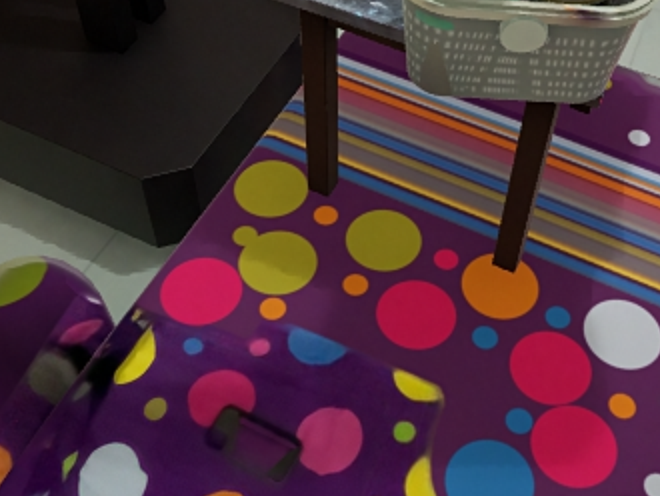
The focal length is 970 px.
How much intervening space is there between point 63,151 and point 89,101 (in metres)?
0.11

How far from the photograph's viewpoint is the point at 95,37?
186.4 centimetres

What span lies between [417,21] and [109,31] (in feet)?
3.08

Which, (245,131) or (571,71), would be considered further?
(245,131)

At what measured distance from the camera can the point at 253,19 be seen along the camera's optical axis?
1921 mm

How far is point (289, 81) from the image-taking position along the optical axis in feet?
6.38

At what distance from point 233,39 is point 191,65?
102 mm

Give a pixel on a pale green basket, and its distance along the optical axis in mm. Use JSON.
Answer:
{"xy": [565, 61], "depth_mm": 1062}

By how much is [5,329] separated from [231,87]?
1.929 feet

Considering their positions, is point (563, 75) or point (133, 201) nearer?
point (563, 75)

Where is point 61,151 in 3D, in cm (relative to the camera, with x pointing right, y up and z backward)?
(-46.7, 17.3, -175.8)

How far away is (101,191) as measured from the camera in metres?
1.80

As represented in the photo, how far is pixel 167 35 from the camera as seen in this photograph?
1896 mm

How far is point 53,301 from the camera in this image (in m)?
1.55

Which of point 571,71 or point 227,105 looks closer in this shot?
point 571,71

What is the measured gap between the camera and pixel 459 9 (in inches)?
38.89

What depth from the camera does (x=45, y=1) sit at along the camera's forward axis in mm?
1950

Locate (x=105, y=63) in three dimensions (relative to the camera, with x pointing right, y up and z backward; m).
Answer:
(-0.418, 0.348, -1.854)
